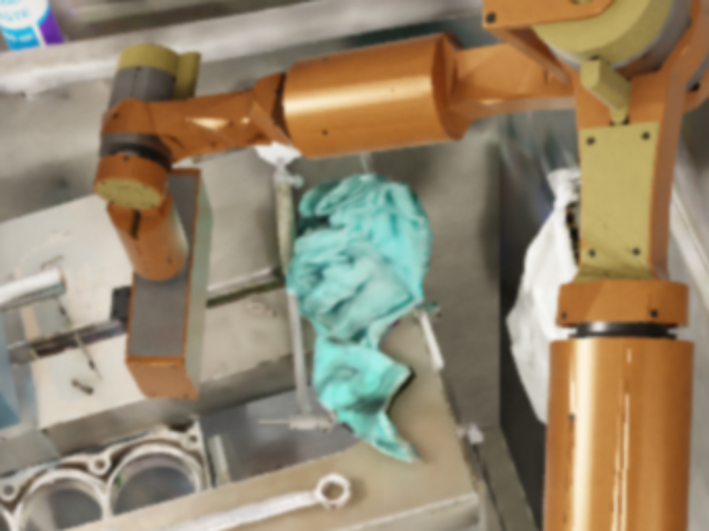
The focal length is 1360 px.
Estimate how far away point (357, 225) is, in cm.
122.0
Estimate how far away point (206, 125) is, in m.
0.838
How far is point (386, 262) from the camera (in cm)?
122.8
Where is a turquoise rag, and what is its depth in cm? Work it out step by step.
Pixel: (347, 227)
Edges: (351, 433), (363, 174)
Size in the image = √((363 − 351)² + (433 − 174)²) = 259 px
Physical size ≈ 23.6 cm
Depth = focal length × physical size ÷ size in the image = 1360 × 23.6 ÷ 259 = 123.9 cm
